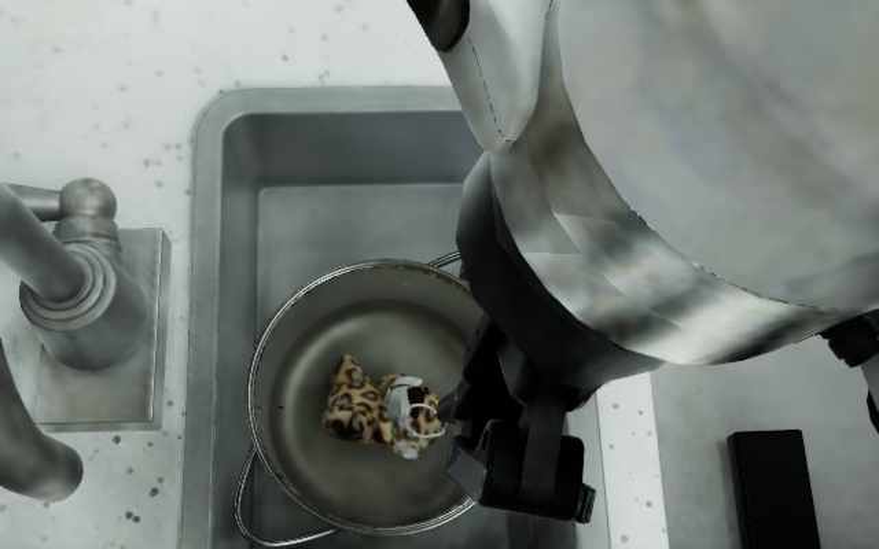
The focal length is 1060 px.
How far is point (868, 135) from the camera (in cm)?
12.4
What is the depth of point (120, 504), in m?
0.461
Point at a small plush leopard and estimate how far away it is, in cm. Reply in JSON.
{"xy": [357, 411], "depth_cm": 50.6}
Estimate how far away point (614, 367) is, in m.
0.252
